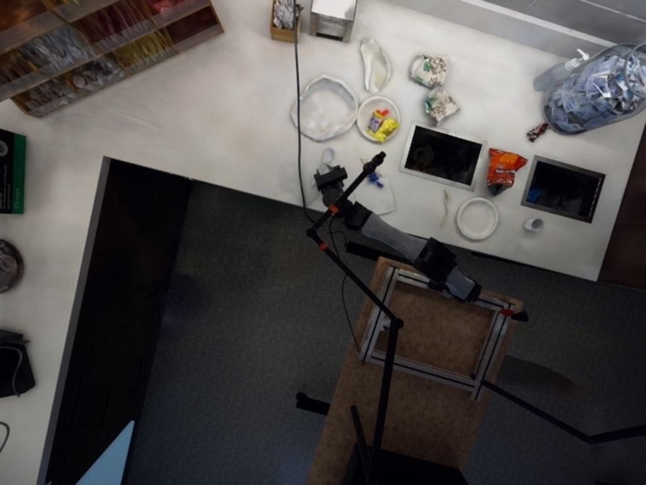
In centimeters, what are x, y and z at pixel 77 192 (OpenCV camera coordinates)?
(-82.8, -16.9, 100.9)

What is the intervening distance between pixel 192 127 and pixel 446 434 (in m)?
1.50

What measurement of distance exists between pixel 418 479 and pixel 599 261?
1.06 metres

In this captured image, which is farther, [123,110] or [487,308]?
[487,308]

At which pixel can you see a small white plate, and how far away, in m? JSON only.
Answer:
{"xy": [378, 104], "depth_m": 1.038}

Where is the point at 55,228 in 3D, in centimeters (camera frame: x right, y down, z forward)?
(-90.7, -4.6, 101.4)

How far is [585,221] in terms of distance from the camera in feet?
3.66

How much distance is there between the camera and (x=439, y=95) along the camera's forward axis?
3.356ft

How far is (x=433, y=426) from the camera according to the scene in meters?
1.19

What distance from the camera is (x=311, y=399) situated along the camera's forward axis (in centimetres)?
192.0

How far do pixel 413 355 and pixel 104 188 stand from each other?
128.8 cm

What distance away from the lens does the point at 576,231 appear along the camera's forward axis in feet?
3.67

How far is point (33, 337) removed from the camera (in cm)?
103.7

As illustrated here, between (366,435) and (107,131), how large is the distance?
4.754ft

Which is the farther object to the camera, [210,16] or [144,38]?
[210,16]

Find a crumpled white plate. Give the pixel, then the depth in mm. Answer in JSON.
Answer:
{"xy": [381, 76], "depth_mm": 1035}

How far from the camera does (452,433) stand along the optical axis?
120.0 centimetres

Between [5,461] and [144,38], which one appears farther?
[5,461]

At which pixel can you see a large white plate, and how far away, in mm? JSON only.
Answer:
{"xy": [346, 107], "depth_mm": 1035}

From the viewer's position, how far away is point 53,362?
1047mm
